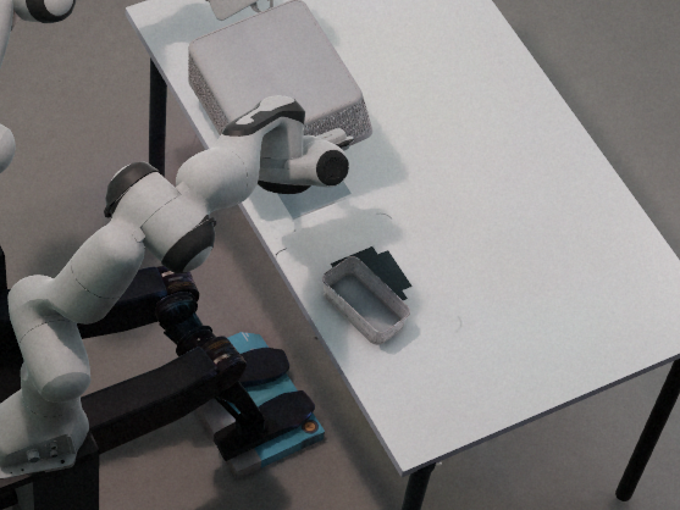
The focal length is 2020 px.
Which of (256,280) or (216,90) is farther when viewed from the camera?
(256,280)

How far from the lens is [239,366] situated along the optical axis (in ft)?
14.168

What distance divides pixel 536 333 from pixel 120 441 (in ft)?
2.951

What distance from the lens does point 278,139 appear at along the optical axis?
381.6 centimetres

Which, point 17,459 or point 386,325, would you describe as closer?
point 17,459

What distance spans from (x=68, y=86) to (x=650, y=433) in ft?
6.045

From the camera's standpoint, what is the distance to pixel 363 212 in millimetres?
4272

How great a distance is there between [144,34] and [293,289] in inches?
29.23

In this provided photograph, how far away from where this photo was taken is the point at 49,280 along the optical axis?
3653 millimetres

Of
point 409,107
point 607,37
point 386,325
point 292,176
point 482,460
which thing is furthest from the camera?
point 607,37

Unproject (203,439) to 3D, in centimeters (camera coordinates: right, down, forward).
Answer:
(-32.5, 43.9, 478.7)

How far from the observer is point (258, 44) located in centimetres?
419.8

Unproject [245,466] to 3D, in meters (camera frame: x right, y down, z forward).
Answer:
(-0.220, 0.495, 4.715)

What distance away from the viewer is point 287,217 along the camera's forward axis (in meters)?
4.246

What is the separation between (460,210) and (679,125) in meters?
1.379

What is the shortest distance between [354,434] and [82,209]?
0.930 meters

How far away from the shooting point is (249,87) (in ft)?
13.561

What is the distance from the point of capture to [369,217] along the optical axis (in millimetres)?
4267

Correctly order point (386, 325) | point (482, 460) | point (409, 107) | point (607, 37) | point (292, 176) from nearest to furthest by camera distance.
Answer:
point (292, 176) < point (386, 325) < point (409, 107) < point (482, 460) < point (607, 37)

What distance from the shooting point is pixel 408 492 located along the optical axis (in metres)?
4.052

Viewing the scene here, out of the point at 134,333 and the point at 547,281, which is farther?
the point at 134,333

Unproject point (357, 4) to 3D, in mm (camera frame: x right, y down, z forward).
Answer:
(39, -573, 4604)

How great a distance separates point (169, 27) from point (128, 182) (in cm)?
107.1
